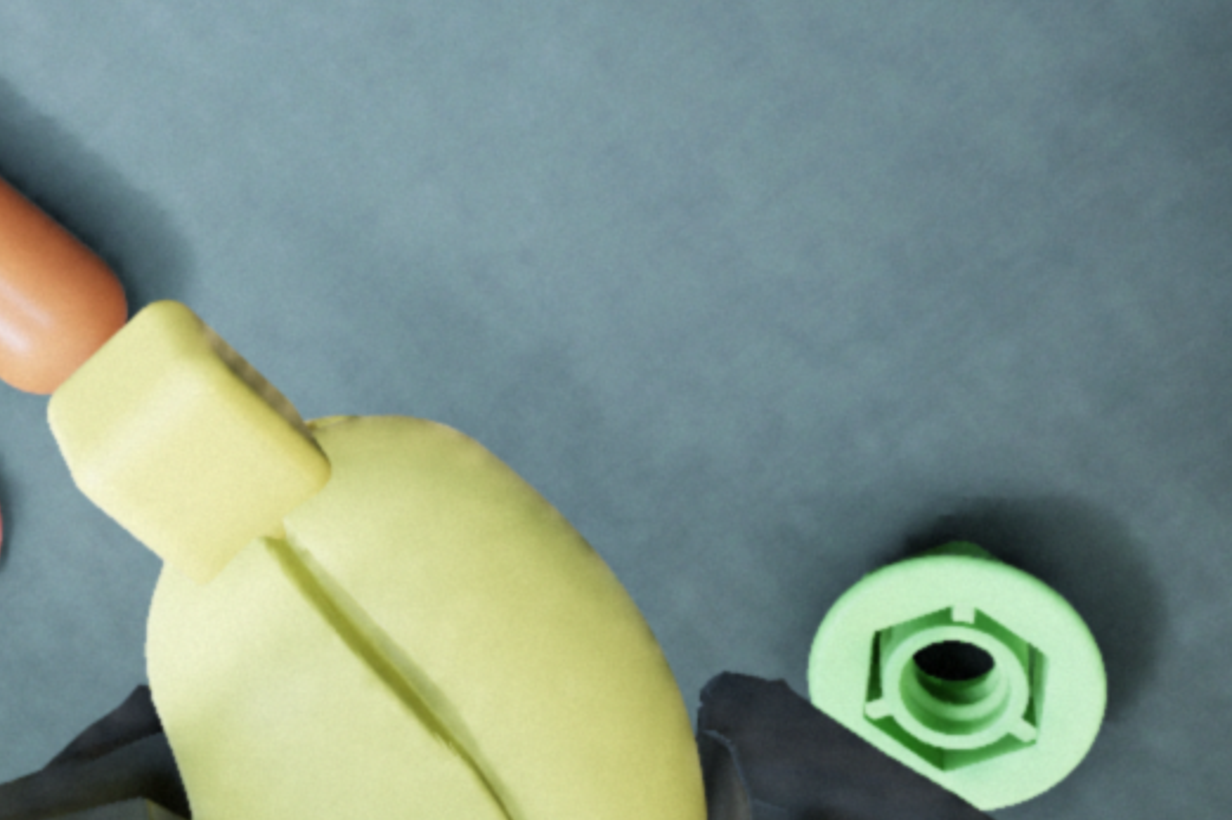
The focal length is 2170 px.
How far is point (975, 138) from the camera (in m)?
0.253
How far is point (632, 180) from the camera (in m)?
0.264
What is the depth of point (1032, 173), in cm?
25.2
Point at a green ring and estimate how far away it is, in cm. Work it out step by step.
Pixel: (1041, 710)
Opposite edges: (842, 593), (1091, 744)
Size in pixels = √((1091 − 842)² + (744 − 593)²) = 291 px
Physical size ≈ 3.4 cm
Distance from the camera = focal length × physical size / size in pixels = 2170 × 3.4 / 291 = 25.4 cm
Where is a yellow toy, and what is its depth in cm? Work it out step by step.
Pixel: (308, 591)
Opposite edges: (146, 670), (571, 526)
Size in pixels = √((571 − 146)² + (670 − 526)²) = 449 px
Physical size ≈ 2.3 cm
Distance from the camera = focal length × physical size / size in pixels = 2170 × 2.3 / 449 = 11.1 cm
